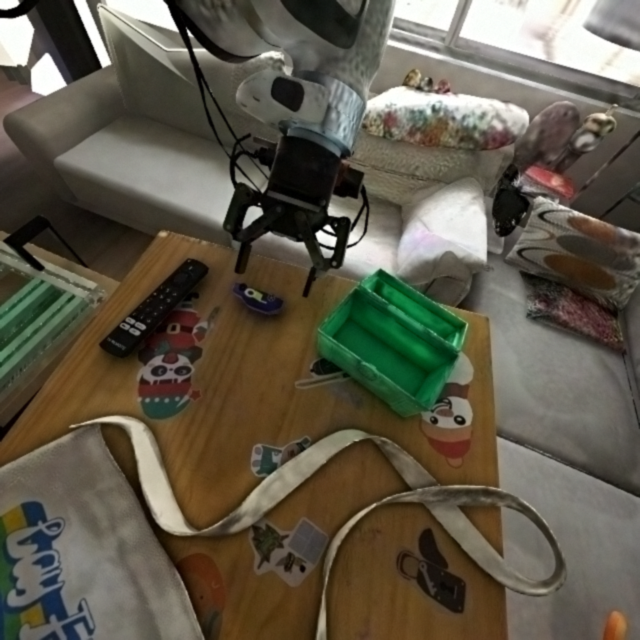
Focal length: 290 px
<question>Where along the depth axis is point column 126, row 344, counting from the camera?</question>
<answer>32.9 cm</answer>
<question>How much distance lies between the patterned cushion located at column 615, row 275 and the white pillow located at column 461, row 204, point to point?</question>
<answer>61.6 cm</answer>
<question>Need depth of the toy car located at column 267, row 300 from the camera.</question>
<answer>36.0 cm</answer>
